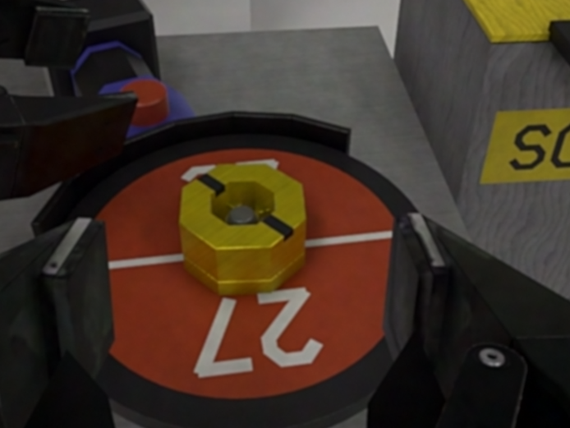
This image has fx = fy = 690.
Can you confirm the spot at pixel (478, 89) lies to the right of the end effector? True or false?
true
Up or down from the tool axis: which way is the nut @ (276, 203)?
down
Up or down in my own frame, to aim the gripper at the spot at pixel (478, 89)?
down
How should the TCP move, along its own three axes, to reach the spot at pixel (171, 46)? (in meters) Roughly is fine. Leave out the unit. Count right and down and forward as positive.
-0.07, 0.05, 0.40
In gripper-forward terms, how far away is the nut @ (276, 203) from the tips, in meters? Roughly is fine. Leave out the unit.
0.09
